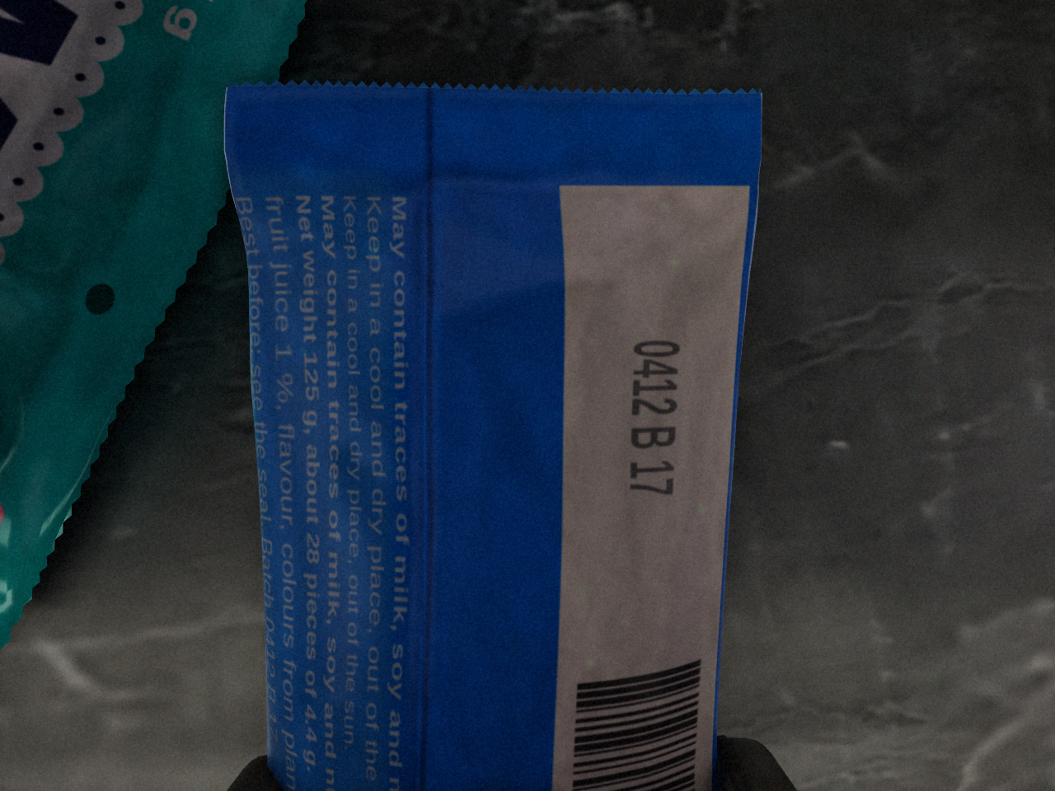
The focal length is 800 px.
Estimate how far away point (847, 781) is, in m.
0.148
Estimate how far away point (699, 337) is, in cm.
8.4
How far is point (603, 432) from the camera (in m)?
0.081
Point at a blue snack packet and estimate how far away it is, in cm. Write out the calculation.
Pixel: (548, 356)
Edge pixels: (254, 435), (734, 435)
Span in the image = 734 − 254 = 480 px
Physical span ≈ 5.1 cm
Distance from the camera = focal length × physical span ÷ span in the image = 800 × 5.1 ÷ 480 = 8.5 cm
